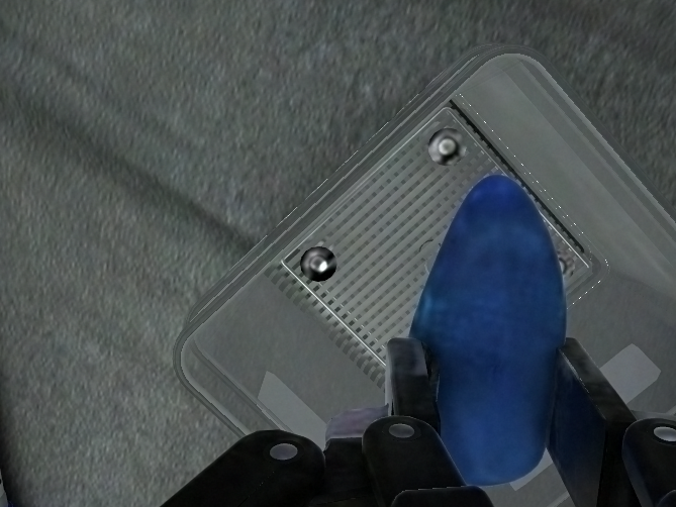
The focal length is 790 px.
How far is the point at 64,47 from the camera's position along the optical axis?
0.247 metres

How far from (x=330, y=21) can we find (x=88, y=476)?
18.0 centimetres

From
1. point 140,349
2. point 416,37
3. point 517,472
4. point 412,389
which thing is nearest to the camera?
point 412,389

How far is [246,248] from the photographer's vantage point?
262mm

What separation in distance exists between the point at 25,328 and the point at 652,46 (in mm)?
224

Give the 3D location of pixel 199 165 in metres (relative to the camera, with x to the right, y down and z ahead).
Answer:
(-0.044, -0.028, 0.254)

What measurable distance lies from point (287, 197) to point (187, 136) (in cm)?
3.7

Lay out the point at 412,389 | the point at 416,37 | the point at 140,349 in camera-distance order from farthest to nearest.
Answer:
the point at 140,349 → the point at 416,37 → the point at 412,389

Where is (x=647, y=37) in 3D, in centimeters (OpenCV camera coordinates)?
(9.6, -6.7, 24.6)

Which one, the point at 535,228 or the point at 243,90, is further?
the point at 243,90

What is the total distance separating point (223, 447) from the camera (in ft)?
0.932

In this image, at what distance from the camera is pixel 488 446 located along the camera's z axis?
6.60 inches

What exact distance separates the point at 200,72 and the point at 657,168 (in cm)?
14.9

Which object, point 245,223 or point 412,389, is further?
point 245,223

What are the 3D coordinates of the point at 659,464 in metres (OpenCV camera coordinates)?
(0.046, 0.030, 0.114)

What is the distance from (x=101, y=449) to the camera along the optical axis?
284mm

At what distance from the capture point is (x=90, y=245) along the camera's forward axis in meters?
0.262

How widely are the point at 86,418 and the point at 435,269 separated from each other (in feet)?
0.556

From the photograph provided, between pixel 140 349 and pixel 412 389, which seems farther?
pixel 140 349

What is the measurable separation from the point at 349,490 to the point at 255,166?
155mm

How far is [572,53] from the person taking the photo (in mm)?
249

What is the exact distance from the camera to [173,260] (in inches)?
10.36

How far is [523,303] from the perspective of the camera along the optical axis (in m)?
0.156
